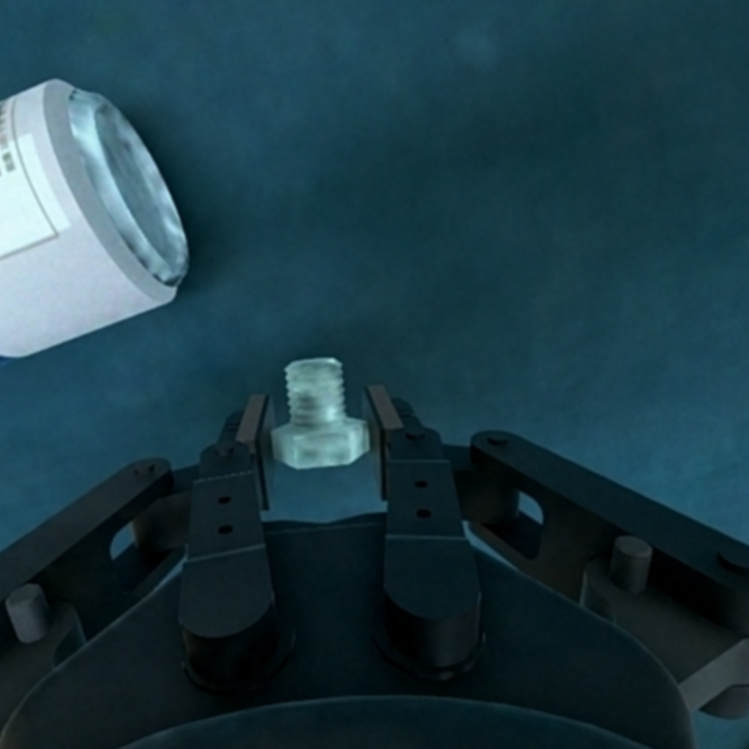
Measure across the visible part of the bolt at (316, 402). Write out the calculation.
Actual span ≈ 3.1 cm
Opposite edges: (312, 359), (322, 465)
Span in the image = √((322 - 312)² + (465 - 359)²) = 106 px
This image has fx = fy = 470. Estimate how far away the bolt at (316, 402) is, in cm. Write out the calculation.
Depth = focal length × actual span / span in the image = 470 × 3.1 / 106 = 13.7 cm
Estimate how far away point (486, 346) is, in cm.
19.4
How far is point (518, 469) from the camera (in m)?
0.098
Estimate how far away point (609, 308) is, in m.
0.190
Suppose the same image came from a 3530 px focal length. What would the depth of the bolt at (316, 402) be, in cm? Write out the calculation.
Depth = focal length × actual span / span in the image = 3530 × 3.1 / 106 = 103.2 cm
